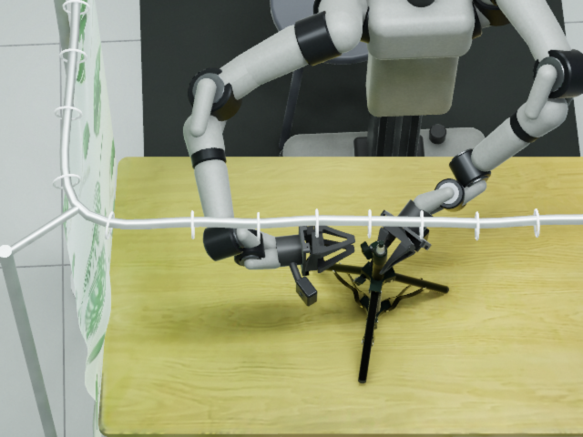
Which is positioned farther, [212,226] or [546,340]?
[546,340]

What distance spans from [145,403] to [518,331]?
2.452 feet

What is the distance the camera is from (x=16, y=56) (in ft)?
18.344

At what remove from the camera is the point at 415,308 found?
4506 mm

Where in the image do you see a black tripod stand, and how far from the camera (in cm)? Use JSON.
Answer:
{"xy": [376, 285], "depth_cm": 433.1}

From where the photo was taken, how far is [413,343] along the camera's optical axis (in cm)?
447.3

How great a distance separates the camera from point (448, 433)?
4.394 metres

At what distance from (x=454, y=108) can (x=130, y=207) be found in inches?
47.66

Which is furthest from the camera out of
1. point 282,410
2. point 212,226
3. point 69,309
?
point 69,309

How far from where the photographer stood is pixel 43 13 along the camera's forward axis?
222.26 inches

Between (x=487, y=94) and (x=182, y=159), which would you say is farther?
(x=487, y=94)

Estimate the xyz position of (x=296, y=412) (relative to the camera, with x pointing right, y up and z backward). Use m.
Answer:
(0.010, -0.377, -4.408)

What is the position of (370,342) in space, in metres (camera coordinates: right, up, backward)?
(0.152, -0.240, -4.387)

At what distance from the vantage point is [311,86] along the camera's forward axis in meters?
5.560

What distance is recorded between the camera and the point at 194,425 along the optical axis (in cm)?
439.5

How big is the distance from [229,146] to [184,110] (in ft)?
0.479

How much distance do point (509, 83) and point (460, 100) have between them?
0.431 ft

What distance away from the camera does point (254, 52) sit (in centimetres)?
419.5
